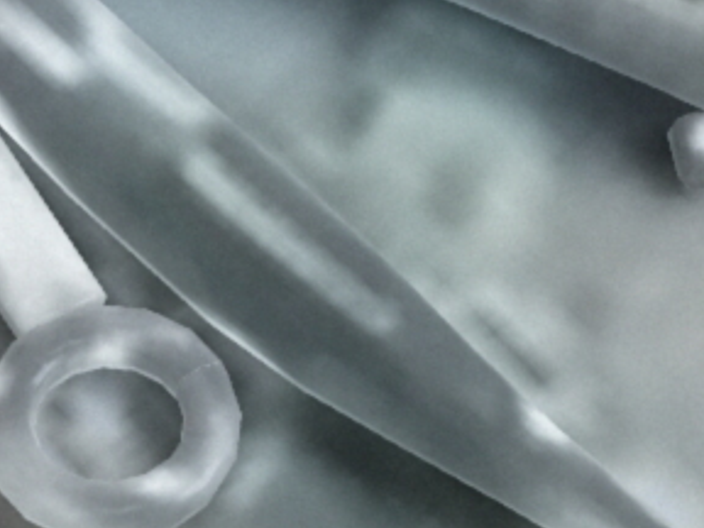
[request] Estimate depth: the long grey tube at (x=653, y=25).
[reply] About 51.7 cm.
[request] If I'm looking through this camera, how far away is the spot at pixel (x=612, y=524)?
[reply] About 49.6 cm.
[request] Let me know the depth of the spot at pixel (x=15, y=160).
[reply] About 51.4 cm.
